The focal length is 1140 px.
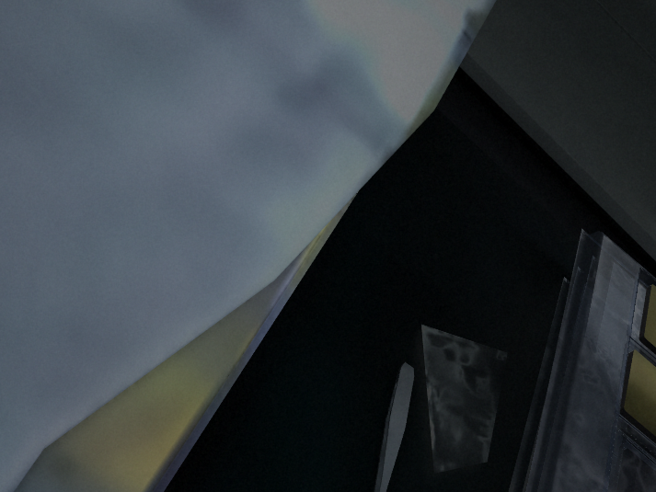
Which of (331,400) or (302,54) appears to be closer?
(302,54)

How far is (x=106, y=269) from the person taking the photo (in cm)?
44.3

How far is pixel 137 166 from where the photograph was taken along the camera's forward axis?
478 mm

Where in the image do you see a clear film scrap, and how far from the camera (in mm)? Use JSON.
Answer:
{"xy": [454, 425], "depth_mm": 674}

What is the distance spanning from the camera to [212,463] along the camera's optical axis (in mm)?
564

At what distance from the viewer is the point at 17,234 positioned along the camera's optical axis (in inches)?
16.74

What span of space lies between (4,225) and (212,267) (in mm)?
91

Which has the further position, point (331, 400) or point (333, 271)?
point (333, 271)

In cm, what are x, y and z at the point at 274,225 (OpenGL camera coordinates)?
(-2.4, 0.9, -51.4)

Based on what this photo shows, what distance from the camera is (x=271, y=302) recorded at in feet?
1.626

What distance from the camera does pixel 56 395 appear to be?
0.405 m

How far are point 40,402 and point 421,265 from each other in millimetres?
373

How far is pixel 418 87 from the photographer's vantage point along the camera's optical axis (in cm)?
63.8

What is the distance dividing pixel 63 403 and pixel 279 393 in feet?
0.714

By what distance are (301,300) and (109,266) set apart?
0.222 meters

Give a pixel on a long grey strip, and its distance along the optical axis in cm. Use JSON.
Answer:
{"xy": [403, 383], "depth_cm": 66.6}

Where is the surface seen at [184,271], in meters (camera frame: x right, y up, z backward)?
(-0.059, -0.011, -0.468)

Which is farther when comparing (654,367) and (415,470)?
(654,367)

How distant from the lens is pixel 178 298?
459mm
